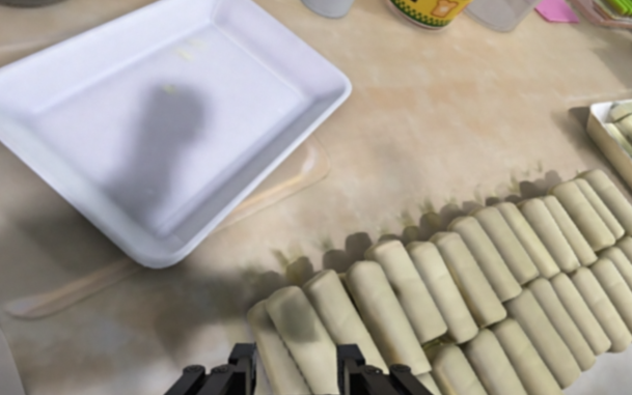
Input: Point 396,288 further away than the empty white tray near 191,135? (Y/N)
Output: N
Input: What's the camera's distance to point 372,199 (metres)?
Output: 0.333 metres
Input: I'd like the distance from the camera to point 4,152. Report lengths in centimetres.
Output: 23.3 centimetres
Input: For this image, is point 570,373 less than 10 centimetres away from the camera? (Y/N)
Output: N
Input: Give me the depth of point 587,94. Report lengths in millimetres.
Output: 572 millimetres
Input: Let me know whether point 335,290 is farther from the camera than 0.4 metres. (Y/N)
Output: N
